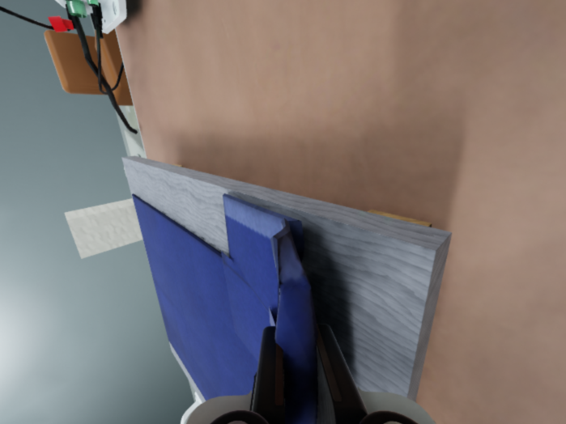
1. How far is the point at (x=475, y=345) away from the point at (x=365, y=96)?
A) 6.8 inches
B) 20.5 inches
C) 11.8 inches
A
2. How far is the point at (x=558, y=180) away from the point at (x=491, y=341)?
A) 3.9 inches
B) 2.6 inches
A
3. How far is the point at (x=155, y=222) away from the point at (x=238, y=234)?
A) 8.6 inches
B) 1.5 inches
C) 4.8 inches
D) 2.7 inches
A
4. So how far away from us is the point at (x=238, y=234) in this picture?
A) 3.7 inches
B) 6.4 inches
B
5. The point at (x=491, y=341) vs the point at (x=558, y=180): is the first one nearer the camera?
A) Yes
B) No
B
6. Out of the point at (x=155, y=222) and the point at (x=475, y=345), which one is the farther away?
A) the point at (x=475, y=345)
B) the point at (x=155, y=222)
B
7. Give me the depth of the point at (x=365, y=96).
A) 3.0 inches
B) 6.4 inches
B
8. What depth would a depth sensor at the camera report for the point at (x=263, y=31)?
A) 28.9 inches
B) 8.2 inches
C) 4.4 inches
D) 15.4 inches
B
